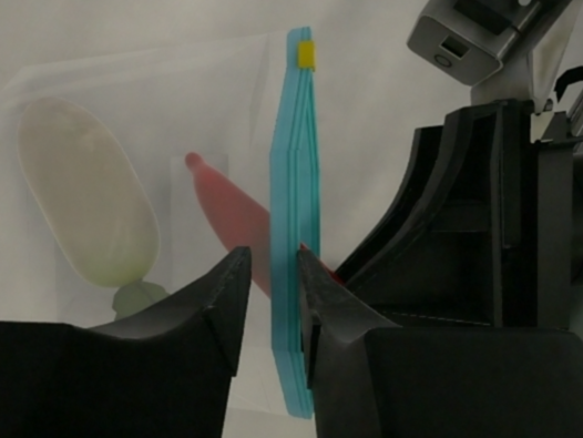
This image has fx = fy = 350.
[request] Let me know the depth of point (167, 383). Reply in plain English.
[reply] Approximately 62mm.
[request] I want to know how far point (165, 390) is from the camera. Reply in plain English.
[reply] Roughly 61mm from the viewpoint.
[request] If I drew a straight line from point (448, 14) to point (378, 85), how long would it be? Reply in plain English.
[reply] Just about 214mm.
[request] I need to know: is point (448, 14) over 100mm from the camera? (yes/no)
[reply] Yes
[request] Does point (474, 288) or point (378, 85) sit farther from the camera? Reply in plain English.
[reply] It would be point (378, 85).
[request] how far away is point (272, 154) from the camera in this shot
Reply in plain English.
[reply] Looks like 149mm.
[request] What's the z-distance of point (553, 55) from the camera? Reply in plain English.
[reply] Point (553, 55) sits about 129mm away.
